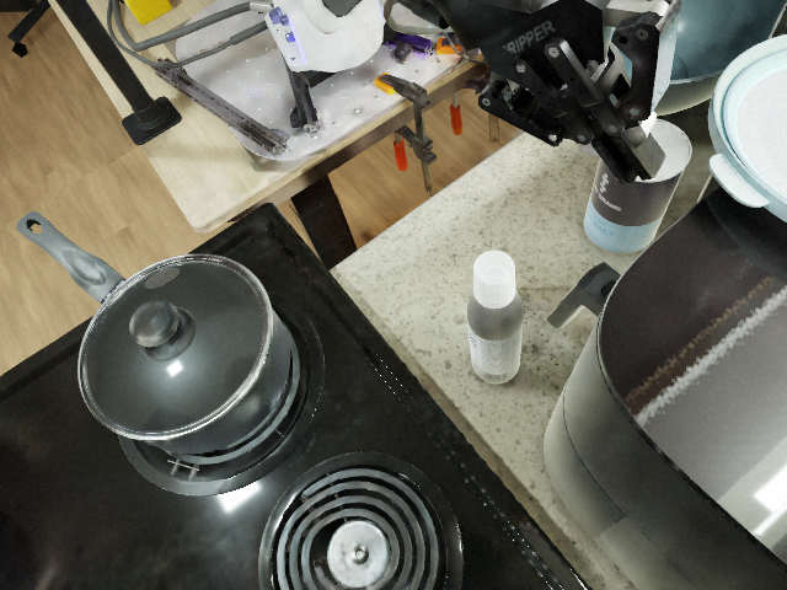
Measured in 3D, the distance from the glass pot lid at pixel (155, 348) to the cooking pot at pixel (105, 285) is 5 in.
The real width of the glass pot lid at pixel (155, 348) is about 7 in.
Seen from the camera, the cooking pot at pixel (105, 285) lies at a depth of 24 in.
